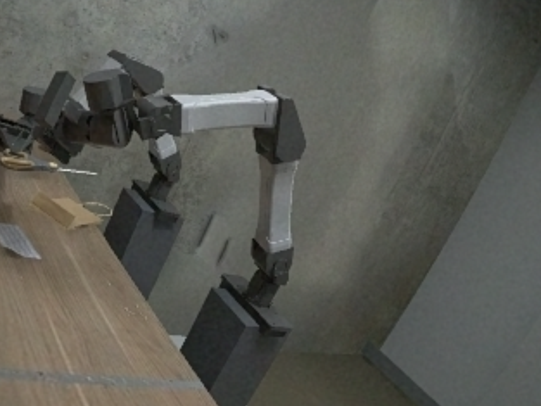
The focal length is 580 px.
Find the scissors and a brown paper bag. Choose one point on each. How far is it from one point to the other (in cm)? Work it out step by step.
Scissors: pixel (23, 163), depth ≈ 107.1 cm
Brown paper bag: pixel (68, 216), depth ≈ 117.3 cm
Offset across the image ≈ 12.2 cm
Depth offset = 117.3 - 107.1 = 10.2 cm
Straight-line distance = √(offset across the image² + depth offset²) = √(12.2² + 10.2²) = 15.9 cm
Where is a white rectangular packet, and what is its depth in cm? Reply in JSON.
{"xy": [7, 237], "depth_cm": 101.2}
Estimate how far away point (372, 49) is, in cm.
233.8
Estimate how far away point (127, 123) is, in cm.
88.5
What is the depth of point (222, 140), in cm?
221.7
